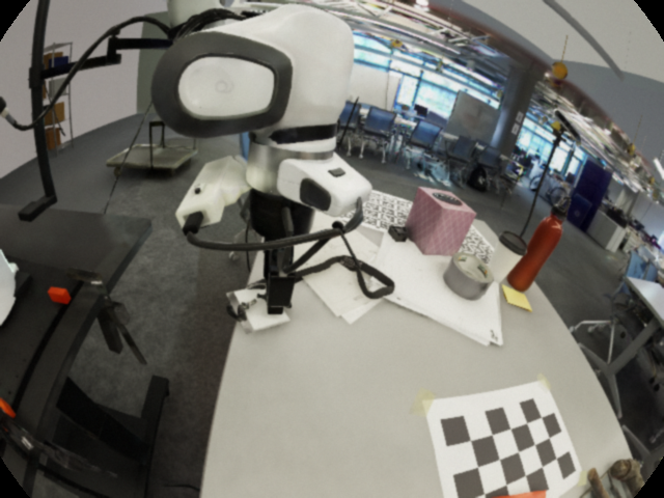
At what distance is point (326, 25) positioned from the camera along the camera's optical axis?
163 millimetres

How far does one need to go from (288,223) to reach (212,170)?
0.383 feet

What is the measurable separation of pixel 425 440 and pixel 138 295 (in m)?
1.460

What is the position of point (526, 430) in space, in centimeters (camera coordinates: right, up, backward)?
(29.5, -27.4, -26.7)

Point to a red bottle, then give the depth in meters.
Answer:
[528,270], 0.541 meters

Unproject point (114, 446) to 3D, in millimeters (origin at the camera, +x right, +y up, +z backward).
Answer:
(-553, -503, -391)

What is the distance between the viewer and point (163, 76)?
0.136 metres

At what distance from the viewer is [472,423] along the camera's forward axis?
281mm

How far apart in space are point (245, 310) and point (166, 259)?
1.384m

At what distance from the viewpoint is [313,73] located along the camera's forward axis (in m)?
0.184

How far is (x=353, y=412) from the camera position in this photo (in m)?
0.284

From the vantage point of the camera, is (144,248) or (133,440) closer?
(133,440)

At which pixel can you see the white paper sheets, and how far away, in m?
(427, 293), 0.491 m

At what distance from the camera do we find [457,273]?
19.40 inches

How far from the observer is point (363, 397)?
302 millimetres

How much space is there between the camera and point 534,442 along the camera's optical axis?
24.8 centimetres

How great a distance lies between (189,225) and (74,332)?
254 mm

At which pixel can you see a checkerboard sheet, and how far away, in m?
[470,427], 0.275 m

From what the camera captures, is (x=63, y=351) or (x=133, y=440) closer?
(x=63, y=351)

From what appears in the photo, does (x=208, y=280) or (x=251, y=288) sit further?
(x=208, y=280)

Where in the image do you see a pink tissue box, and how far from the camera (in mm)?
[430, 214], 578 mm
